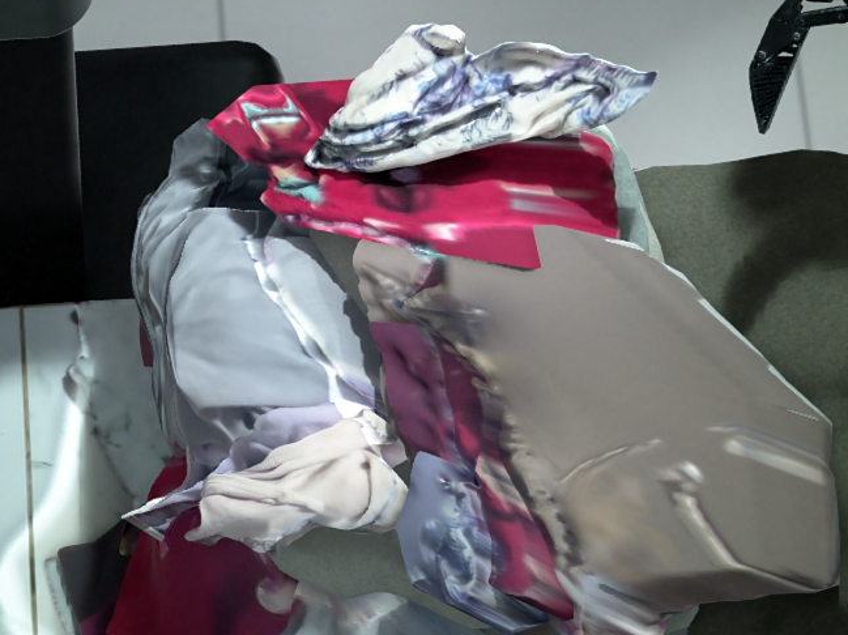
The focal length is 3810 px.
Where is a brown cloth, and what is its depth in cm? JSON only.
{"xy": [693, 434], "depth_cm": 243.9}
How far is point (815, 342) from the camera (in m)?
2.515
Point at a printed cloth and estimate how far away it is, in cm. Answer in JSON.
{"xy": [409, 92], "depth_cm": 248.0}
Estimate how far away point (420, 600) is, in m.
2.444
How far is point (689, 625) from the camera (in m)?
2.467
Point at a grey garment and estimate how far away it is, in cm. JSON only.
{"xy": [260, 312], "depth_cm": 246.2}
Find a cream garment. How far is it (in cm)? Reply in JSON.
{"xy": [281, 508], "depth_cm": 241.1}
